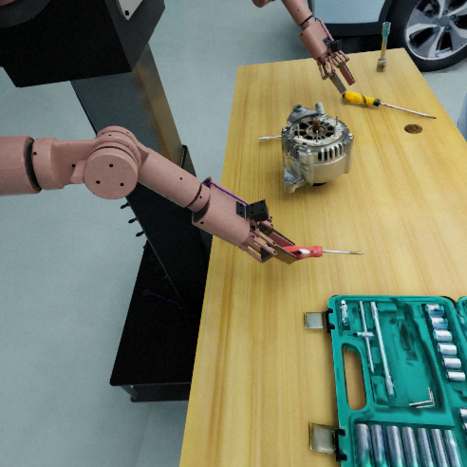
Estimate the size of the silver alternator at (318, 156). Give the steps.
Actual span ~ 16.8 cm
Edge pixels: (315, 111), (320, 185)
Apparent span = sqrt((320 - 315)**2 + (185 - 111)**2) = 74 px
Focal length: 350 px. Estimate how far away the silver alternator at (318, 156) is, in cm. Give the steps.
Distance from the camera = focal length * actual span / apparent span = 350 * 16.8 / 74 = 79.5 cm
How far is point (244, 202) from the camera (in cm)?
54.8
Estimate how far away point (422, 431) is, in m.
0.44
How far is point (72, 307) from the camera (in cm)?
163.7
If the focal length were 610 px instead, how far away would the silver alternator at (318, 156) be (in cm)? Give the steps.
Distance from the camera = focal length * actual span / apparent span = 610 * 16.8 / 74 = 138.5 cm
